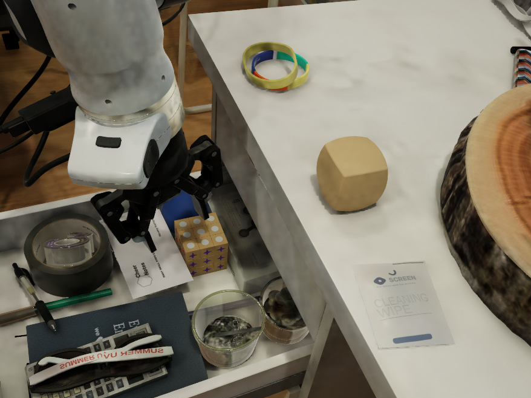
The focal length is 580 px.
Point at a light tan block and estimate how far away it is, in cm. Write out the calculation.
Position in the image: (343, 184)
Opposite edges: (343, 137), (361, 208)
Span in the image = √((361 − 343)² + (208 − 137)²) = 73 px
Actual span ≈ 6.7 cm
Depth = focal length × actual span / span in the image = 580 × 6.7 / 73 = 53.2 cm
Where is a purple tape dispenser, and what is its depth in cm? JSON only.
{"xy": [75, 250], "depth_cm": 69.9}
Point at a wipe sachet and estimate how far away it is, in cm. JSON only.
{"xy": [393, 316], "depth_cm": 47.5}
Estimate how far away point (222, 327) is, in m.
0.71
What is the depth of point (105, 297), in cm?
73.7
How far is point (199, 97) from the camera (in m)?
1.82
